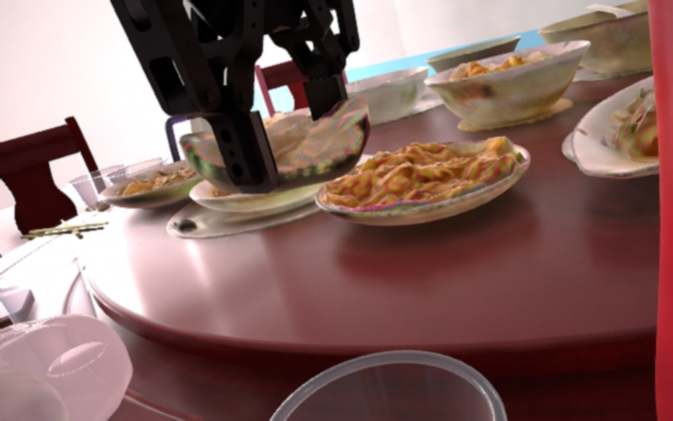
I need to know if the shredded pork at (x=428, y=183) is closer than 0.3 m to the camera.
nope
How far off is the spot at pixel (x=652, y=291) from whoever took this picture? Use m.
0.246 m
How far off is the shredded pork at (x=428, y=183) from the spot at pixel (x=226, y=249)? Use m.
0.192 m
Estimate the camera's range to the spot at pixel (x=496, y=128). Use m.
0.639 m
